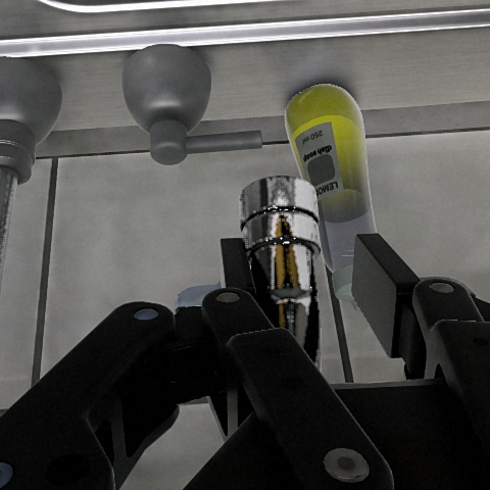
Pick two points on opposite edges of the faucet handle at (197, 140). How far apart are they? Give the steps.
Real size ≈ 6.9 cm
Opposite edges: (150, 140), (262, 140)
Size in pixels = 262 - 150 = 112 px
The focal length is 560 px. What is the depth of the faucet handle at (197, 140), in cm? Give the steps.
Distance from the camera = focal length · real size / size in pixels = 560 · 6.9 / 112 = 34.5 cm
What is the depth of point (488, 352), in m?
0.094
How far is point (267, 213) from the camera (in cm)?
15.2
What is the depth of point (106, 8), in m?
0.338
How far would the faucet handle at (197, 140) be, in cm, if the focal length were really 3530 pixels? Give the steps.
Distance from the camera = focal length · real size / size in pixels = 3530 · 6.9 / 112 = 217.5 cm
